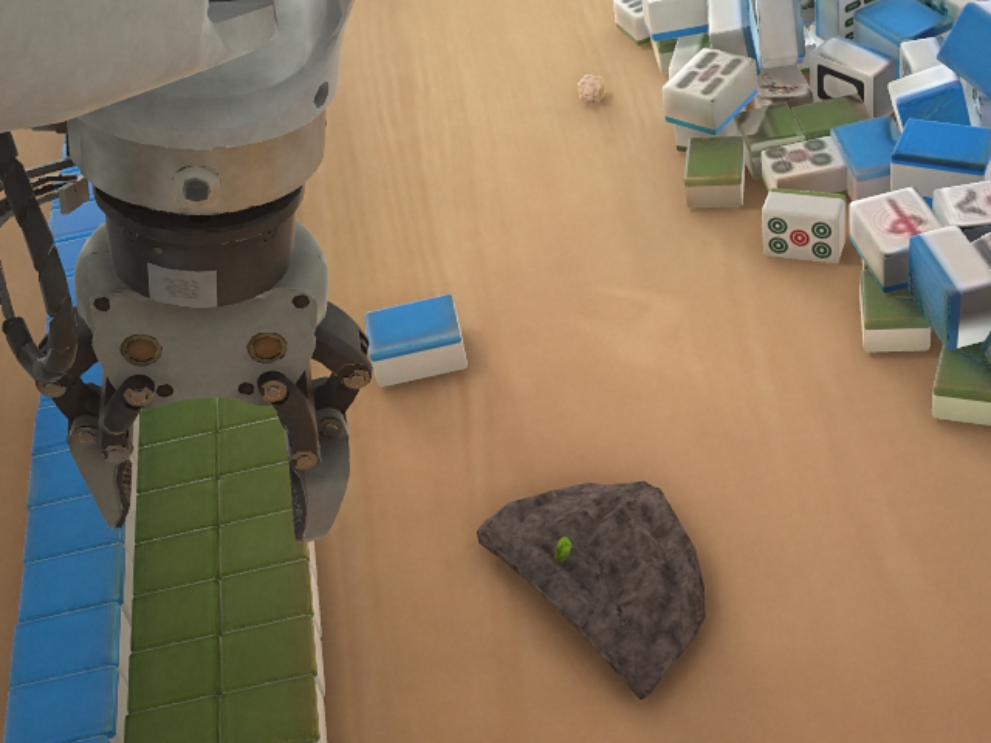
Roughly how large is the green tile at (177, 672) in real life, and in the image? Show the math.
Physical size ≈ 3.6 cm
Endpoints: (128, 681), (221, 665)
Size in pixels = √((221 − 128)² + (681 − 665)²) = 94 px
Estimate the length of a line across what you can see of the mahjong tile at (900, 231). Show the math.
Physical size ≈ 3.6 cm
Endpoints: (861, 255), (932, 212)
Size in pixels = √((932 − 861)² + (255 − 212)²) = 83 px
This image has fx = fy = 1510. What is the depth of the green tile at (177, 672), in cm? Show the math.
Distance = focal length × physical size / size in pixels = 1510 × 3.6 / 94 = 57.8 cm
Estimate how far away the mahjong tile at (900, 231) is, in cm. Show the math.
Distance = focal length × physical size / size in pixels = 1510 × 3.6 / 83 = 65.5 cm
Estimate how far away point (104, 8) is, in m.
0.288
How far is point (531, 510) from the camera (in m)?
0.615
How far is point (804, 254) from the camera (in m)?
0.718
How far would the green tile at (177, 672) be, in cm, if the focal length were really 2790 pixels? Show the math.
Distance = focal length × physical size / size in pixels = 2790 × 3.6 / 94 = 106.9 cm
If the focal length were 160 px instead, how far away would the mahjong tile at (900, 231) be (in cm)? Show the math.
Distance = focal length × physical size / size in pixels = 160 × 3.6 / 83 = 6.9 cm
